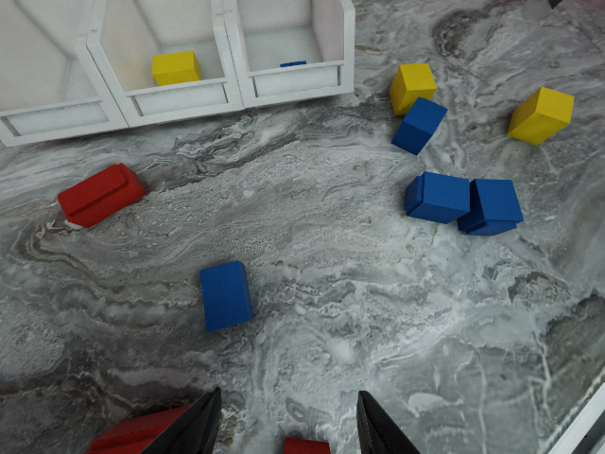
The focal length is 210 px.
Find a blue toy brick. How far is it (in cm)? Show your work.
Pixel: (226, 294)
Edge pixels: (219, 264), (230, 326)
Span in pixels = √((230 − 219)² + (326 − 264)²) = 63 px
Real span ≈ 4.8 cm
Distance = focal length × real span / span in pixels = 210 × 4.8 / 63 = 16.0 cm
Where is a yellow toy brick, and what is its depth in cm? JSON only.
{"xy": [403, 94], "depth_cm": 23.2}
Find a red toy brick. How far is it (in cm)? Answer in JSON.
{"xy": [108, 187], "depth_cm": 20.1}
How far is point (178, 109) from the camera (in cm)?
21.9
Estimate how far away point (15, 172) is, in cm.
23.8
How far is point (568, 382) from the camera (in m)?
0.167
